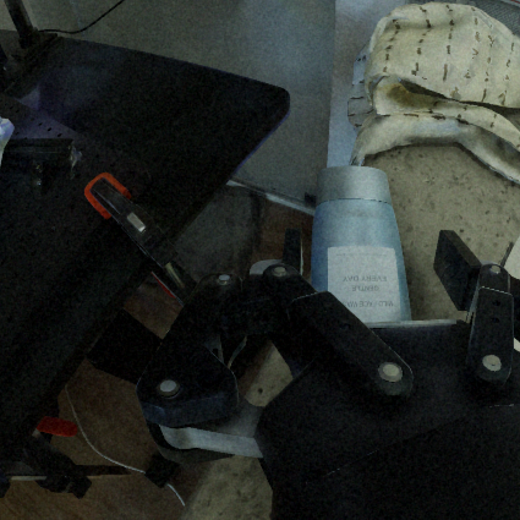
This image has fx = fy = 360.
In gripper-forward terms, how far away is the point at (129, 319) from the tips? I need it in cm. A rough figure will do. 15
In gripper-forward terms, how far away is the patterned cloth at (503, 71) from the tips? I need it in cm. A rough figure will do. 12
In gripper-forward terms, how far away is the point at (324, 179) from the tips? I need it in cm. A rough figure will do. 3
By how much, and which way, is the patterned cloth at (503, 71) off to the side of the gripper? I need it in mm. right by 128
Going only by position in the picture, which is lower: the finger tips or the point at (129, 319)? the point at (129, 319)
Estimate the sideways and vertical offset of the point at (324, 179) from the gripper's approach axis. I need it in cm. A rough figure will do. left by 2 / up by 2
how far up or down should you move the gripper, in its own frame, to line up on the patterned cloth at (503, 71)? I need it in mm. up by 94
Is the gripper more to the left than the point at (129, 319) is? no
